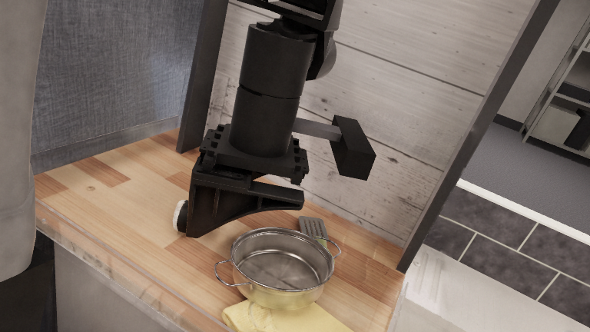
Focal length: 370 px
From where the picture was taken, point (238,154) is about 324mm away.
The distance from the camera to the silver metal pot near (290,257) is 395mm.
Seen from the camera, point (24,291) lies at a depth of 119mm.
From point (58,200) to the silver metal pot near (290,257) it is 244mm.
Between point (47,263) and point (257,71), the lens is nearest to point (47,263).
